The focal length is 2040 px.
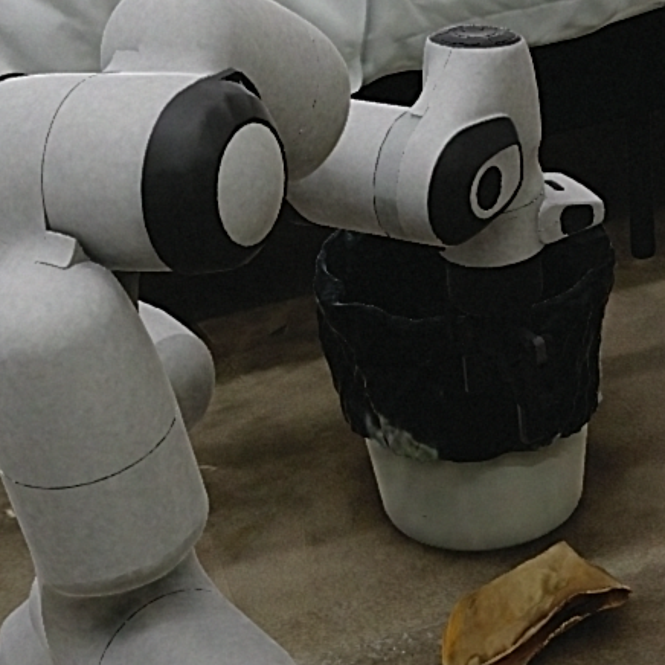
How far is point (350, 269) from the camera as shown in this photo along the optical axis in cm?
194.6

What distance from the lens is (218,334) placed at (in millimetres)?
2344

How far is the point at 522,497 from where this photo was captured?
1.894m

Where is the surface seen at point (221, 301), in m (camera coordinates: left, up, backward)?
(0.131, 0.037, -2.411)

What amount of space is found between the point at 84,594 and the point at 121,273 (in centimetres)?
18.9

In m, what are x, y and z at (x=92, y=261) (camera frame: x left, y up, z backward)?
(0.134, 0.040, -1.140)

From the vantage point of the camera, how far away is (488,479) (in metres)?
1.872

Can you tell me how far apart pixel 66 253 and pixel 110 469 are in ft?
0.398

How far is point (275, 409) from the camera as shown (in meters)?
2.191

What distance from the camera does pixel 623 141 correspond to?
2.649 meters

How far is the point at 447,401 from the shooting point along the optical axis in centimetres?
179.8

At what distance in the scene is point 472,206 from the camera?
4.798 feet

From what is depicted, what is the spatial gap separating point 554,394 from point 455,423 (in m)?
0.213

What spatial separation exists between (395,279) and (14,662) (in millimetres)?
539
